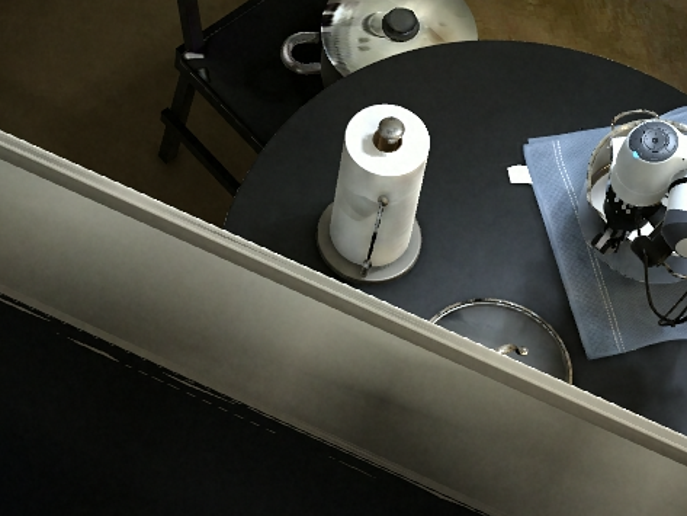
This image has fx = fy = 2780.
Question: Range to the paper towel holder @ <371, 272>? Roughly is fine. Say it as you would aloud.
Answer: Four hundred forty centimetres

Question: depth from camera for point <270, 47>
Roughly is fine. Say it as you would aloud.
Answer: Four hundred ninety-six centimetres

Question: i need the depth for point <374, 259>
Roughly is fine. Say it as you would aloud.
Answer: Four hundred thirty-eight centimetres

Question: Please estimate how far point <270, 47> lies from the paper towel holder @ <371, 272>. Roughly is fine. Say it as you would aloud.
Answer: Seventy-one centimetres

